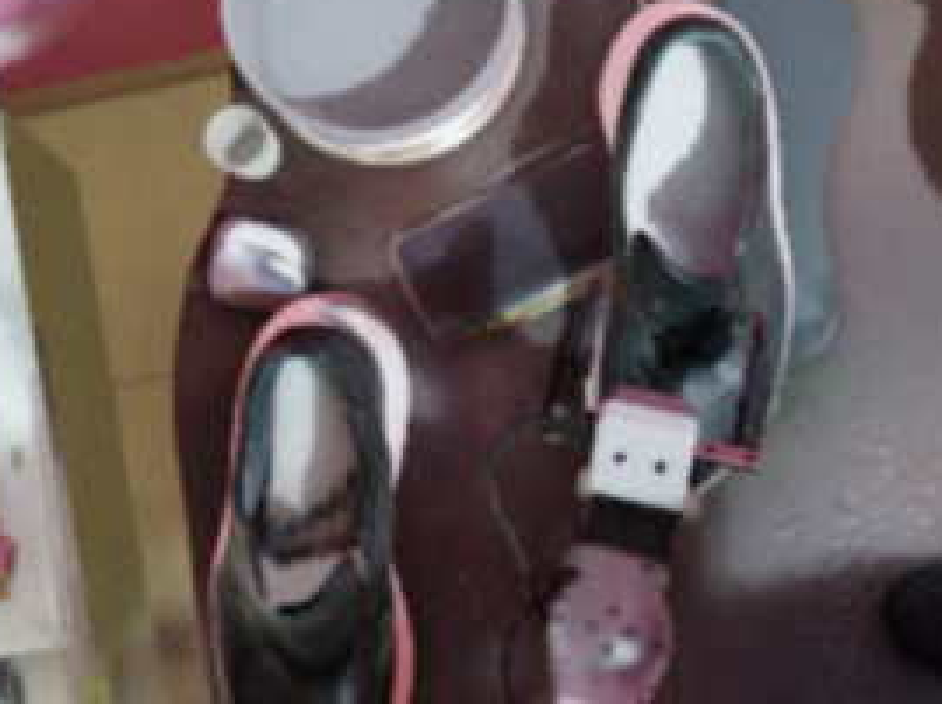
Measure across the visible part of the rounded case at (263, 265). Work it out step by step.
Physical size ≈ 6.2 cm
Edges: (210, 257), (307, 273)
Size in pixels = sqrt((307 - 210)^2 + (273 - 257)^2) = 98 px
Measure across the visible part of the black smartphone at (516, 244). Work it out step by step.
Physical size ≈ 7.7 cm
Edges: (492, 193), (547, 307)
Size in pixels = sqrt((547 - 492)^2 + (307 - 193)^2) = 127 px
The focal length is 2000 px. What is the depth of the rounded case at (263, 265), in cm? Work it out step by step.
Depth = focal length * physical size / size in pixels = 2000 * 6.2 / 98 = 126.5 cm
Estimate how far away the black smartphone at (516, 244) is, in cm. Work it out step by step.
Depth = focal length * physical size / size in pixels = 2000 * 7.7 / 127 = 121.3 cm
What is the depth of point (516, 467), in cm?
120.2
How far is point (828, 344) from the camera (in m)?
1.19
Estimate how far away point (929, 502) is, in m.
1.17
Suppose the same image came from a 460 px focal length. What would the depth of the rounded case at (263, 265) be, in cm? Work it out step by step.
Depth = focal length * physical size / size in pixels = 460 * 6.2 / 98 = 29.1 cm
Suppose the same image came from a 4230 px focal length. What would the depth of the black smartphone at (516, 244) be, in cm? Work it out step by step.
Depth = focal length * physical size / size in pixels = 4230 * 7.7 / 127 = 256.5 cm
